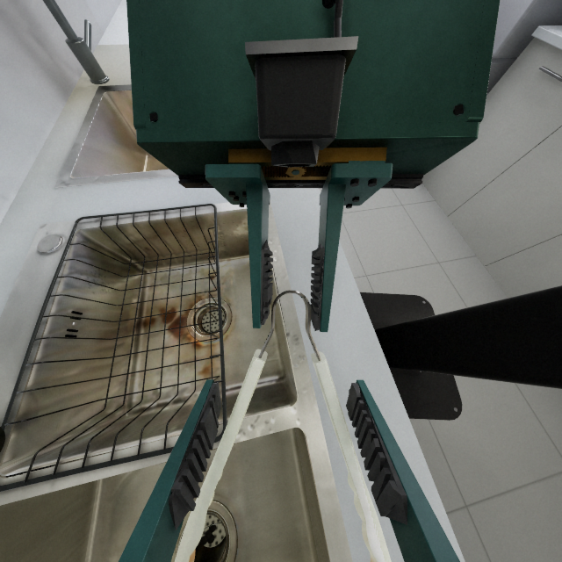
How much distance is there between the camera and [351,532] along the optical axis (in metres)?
0.174

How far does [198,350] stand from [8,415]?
23.6 cm

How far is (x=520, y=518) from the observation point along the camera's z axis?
0.779 metres

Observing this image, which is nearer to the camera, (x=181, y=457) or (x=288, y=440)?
(x=181, y=457)

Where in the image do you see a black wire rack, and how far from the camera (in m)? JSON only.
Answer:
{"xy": [71, 235], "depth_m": 0.296}

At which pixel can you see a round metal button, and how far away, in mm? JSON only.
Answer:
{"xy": [54, 240], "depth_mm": 294}

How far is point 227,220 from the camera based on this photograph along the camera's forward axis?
360mm

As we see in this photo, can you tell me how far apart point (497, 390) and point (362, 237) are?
47.72 inches

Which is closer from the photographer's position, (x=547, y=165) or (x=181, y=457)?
(x=181, y=457)

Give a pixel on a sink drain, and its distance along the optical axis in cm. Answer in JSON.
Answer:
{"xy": [233, 541], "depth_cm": 28.8}

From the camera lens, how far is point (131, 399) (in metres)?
0.354

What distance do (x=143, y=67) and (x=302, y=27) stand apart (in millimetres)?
70

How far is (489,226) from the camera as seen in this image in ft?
4.042

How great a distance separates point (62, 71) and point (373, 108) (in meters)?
0.927

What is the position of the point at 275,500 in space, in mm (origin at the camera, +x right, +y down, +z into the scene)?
(-10, 395, 306)

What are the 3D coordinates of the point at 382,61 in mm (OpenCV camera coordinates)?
(41, -89, 69)

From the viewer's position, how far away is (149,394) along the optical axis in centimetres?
36.0

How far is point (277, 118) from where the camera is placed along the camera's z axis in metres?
0.049

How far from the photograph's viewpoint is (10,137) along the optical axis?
0.343m

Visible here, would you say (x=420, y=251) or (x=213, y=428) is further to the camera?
(x=420, y=251)
